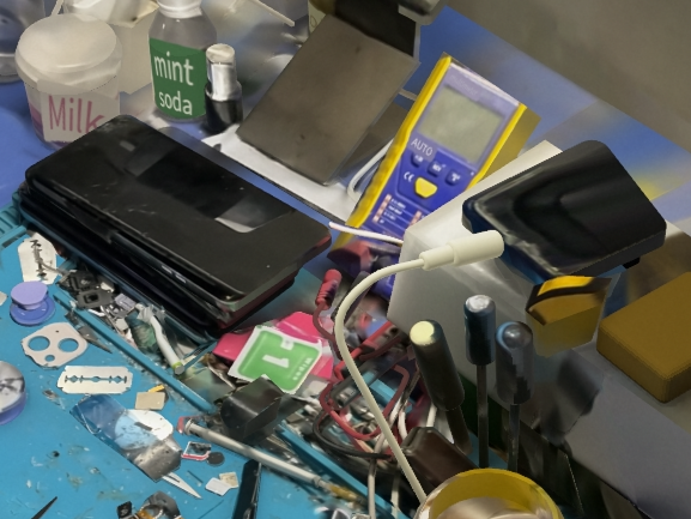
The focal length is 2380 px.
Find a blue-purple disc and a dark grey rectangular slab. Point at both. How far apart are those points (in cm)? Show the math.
Blue-purple disc: pixel (47, 309), depth ≈ 153.3 cm
Dark grey rectangular slab: pixel (374, 42), depth ≈ 166.1 cm
Offset in the image plane ≈ 27.9 cm
Depth offset = 166.1 - 153.3 = 12.8 cm
Total distance = sqrt(offset in the image plane^2 + depth offset^2) = sqrt(27.9^2 + 12.8^2) = 30.7 cm
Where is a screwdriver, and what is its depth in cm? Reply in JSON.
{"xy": [484, 337], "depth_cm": 135.0}
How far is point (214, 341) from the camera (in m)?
1.512
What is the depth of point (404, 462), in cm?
136.3
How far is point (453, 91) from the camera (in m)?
1.547
